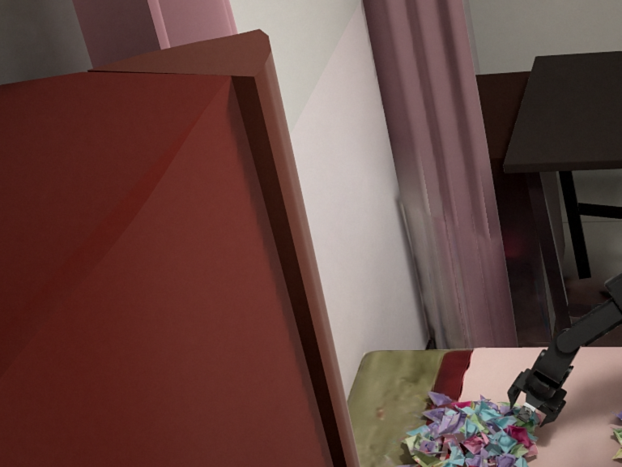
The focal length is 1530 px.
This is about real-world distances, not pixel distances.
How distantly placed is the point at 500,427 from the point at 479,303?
89.7cm

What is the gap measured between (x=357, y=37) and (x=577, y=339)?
1.020 metres

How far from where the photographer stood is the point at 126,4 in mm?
2054

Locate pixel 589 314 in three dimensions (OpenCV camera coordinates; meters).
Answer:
(0.583, 0.169, 3.206)

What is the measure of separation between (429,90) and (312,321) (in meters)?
1.788

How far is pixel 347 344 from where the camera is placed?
3.644m

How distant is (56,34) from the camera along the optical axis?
2.307m

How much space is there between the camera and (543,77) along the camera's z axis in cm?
427.5

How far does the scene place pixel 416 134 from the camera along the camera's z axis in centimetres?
393.7

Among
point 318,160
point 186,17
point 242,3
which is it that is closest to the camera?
point 186,17

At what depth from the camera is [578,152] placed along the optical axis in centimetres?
389.5

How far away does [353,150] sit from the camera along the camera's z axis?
12.250 ft

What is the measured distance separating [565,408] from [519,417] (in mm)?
234

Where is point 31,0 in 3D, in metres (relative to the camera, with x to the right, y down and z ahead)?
(-0.409, -0.340, 2.237)

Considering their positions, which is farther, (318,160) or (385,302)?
(385,302)

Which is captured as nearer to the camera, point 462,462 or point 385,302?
point 462,462

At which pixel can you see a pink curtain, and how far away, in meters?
(459,319), 4.250 meters

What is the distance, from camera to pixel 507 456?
10.673ft
